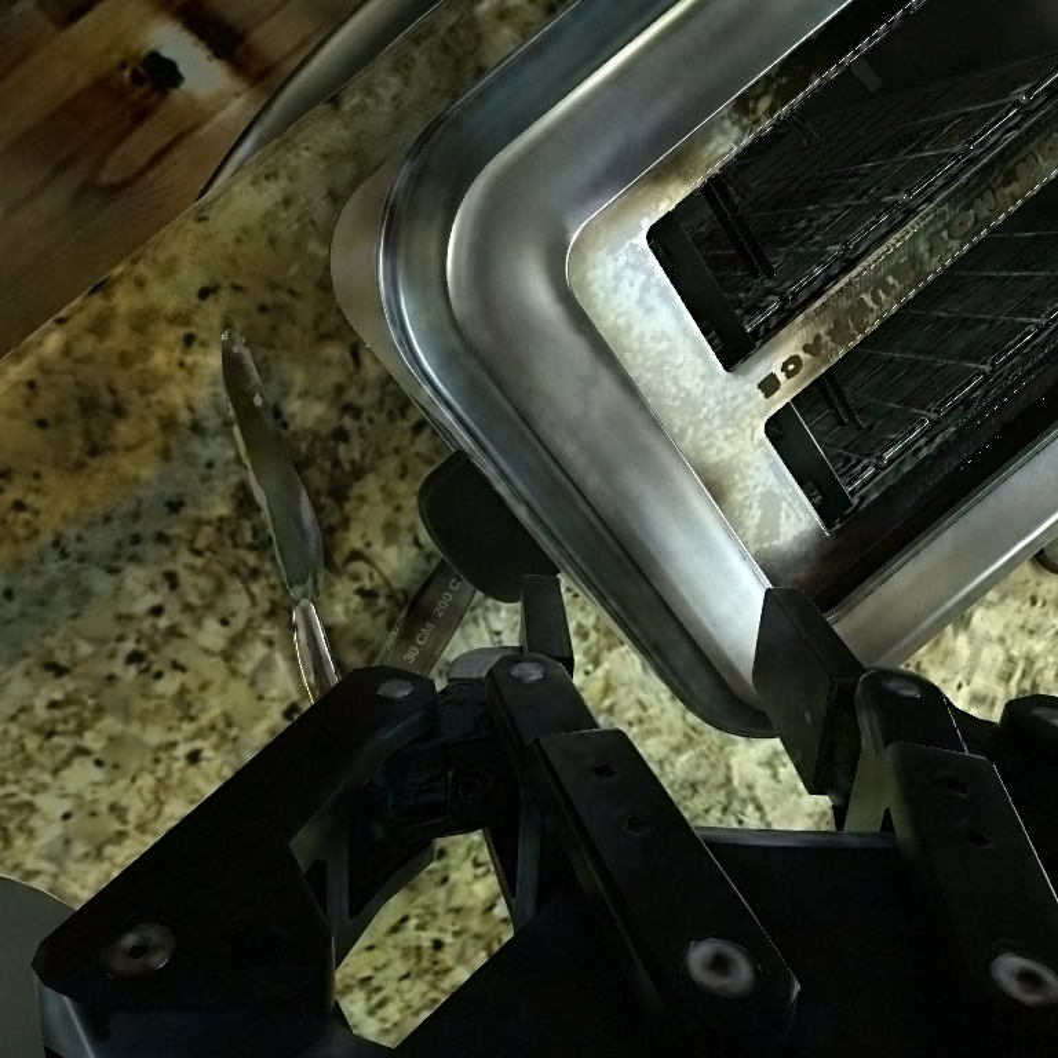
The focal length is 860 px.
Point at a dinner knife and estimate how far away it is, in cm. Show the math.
Location: (252, 419)
Opposite edges: (261, 519), (311, 505)
Size in the image = √((311 - 261)² + (519 - 505)²) = 52 px
Actual size ≈ 2.1 cm
Distance from the camera = focal length × actual size / size in the image = 860 × 2.1 / 52 = 34.7 cm
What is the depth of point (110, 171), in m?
1.098
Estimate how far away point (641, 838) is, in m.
0.083
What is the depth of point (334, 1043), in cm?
7.4
